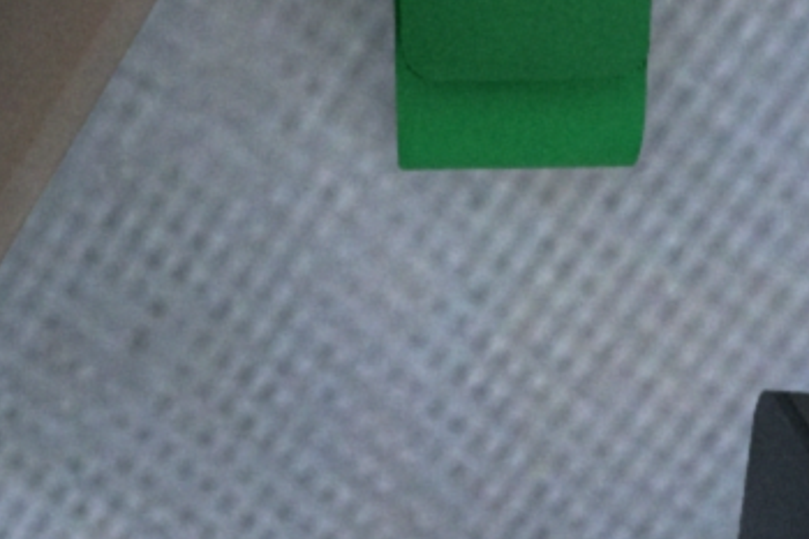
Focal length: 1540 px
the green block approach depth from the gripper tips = 216 mm.
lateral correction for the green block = 28 mm to the right.
